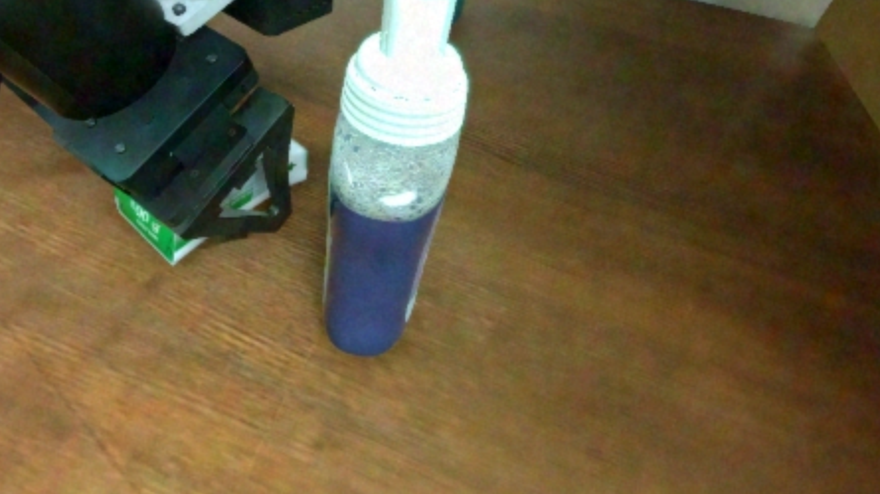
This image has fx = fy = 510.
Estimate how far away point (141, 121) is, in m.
0.18
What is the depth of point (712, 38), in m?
0.53
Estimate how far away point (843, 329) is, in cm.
27.0
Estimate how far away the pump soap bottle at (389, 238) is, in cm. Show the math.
Real size ~ 3.8 cm
Edge pixels: (328, 229), (428, 245)
Apparent size = sqrt((428 - 328)**2 + (245 - 229)**2) = 101 px
Distance from the camera = focal length * real size / apparent size = 510 * 3.8 / 101 = 19.2 cm
